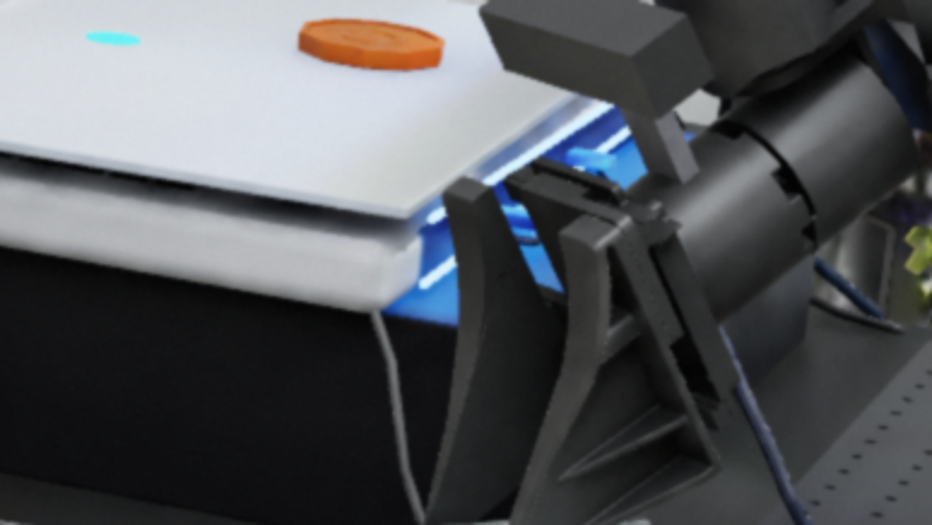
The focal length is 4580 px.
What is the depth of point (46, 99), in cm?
180.8
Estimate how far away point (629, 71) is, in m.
1.480
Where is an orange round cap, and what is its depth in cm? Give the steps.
Position in the image: (335, 37)
Opposite edges: (298, 39), (442, 49)
Size in the image = √((442 − 298)² + (49 − 39)²) = 144 px
Real size ≈ 6.1 cm
Depth = focal length × real size ÷ size in the image = 4580 × 6.1 ÷ 144 = 194.0 cm
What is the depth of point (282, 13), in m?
2.025
